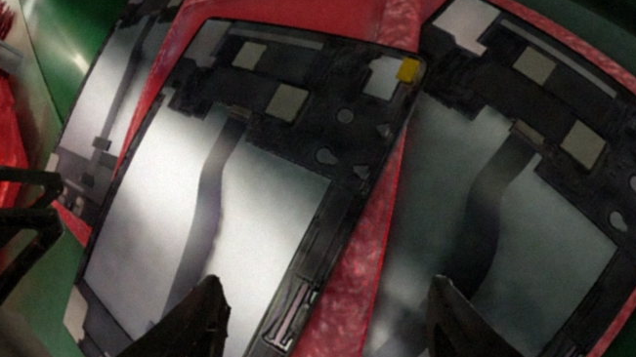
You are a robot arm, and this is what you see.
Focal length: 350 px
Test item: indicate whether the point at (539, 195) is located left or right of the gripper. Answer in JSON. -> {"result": "right"}
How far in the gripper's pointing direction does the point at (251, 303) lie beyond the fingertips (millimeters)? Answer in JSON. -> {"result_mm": 25}
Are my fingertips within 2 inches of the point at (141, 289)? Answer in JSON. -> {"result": false}
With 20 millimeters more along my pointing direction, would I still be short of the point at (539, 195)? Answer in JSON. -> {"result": true}
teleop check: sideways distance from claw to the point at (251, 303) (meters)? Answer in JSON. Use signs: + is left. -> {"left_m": 0.035}
